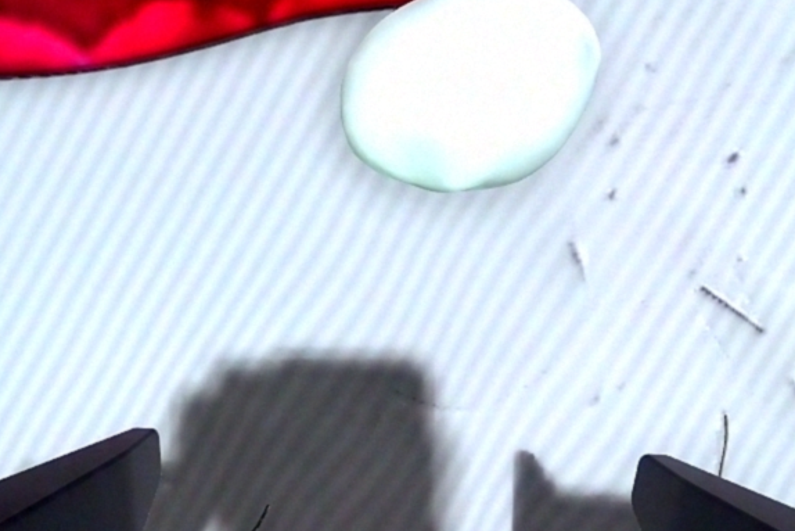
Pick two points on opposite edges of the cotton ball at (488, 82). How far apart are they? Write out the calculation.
Actual span ≈ 6.0 cm
Edges: (341, 107), (599, 64)
Span in pixels = sqrt((599 - 341)^2 + (107 - 64)^2) = 262 px
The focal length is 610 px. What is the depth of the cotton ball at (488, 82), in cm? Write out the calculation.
Depth = focal length * actual span / span in pixels = 610 * 6.0 / 262 = 14.0 cm
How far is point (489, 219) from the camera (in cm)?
17.6
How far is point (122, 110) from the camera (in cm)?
17.9
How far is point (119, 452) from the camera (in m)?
0.094
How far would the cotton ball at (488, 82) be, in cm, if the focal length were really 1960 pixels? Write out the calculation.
Depth = focal length * actual span / span in pixels = 1960 * 6.0 / 262 = 44.9 cm
